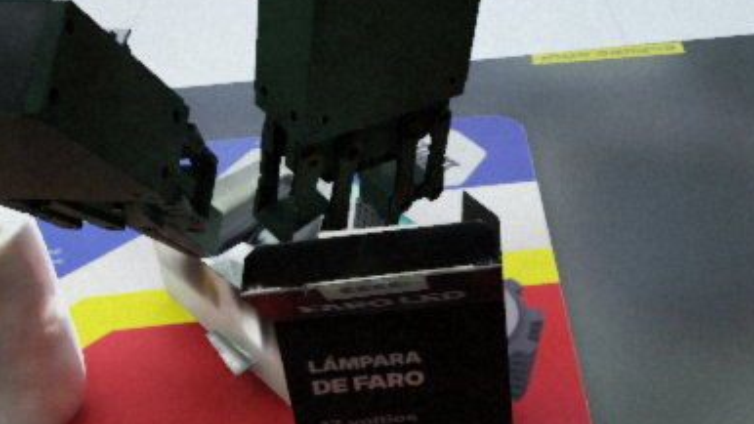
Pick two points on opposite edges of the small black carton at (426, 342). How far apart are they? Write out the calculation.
Physical size ≈ 9.2 cm
Edge pixels: (281, 357), (507, 334)
Size in the image = √((507 − 281)² + (357 − 334)²) = 227 px
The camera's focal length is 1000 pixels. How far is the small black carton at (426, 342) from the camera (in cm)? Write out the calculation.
Depth = focal length × physical size ÷ size in the image = 1000 × 9.2 ÷ 227 = 40.5 cm
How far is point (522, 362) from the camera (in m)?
0.52
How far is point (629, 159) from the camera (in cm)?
68.7
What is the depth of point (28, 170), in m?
0.35
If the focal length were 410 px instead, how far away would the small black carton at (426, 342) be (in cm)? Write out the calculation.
Depth = focal length × physical size ÷ size in the image = 410 × 9.2 ÷ 227 = 16.6 cm
